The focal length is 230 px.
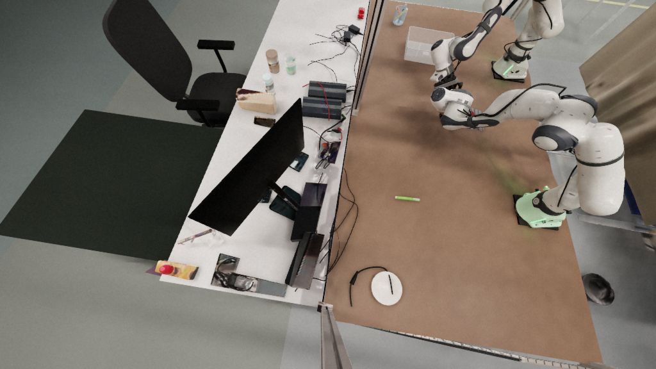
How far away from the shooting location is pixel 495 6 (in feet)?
3.619

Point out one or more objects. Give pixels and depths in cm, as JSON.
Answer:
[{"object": "yellow box", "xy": [169, 270], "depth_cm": 100.4}, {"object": "white disc", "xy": [386, 295], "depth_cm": 103.9}, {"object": "dark upright box", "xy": [299, 270], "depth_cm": 93.4}, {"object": "power supply", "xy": [315, 109], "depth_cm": 140.9}, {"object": "screen", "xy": [239, 186], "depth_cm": 80.4}, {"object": "tissue box", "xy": [268, 102], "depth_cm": 135.0}]

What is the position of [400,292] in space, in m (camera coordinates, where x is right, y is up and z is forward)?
(0.326, -0.484, 1.036)

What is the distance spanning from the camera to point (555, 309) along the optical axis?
1.043 metres

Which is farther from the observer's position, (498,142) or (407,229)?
(498,142)

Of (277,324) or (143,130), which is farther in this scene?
(277,324)

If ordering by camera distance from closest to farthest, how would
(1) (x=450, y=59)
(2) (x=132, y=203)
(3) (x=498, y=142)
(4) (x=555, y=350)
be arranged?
1. (4) (x=555, y=350)
2. (2) (x=132, y=203)
3. (1) (x=450, y=59)
4. (3) (x=498, y=142)

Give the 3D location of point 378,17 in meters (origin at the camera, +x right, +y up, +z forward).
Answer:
(0.208, 0.691, 0.958)

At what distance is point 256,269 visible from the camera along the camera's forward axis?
42.21 inches

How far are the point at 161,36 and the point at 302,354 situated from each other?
7.474 feet

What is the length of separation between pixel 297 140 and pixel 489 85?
1.448 m

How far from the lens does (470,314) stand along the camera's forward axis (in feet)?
3.361

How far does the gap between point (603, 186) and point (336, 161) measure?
3.500 feet

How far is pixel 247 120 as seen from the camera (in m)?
1.411

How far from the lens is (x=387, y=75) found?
159.6cm

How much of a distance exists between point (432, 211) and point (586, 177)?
0.566 metres

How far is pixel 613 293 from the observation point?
67.04 inches

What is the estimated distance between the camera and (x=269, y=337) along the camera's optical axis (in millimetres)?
1579
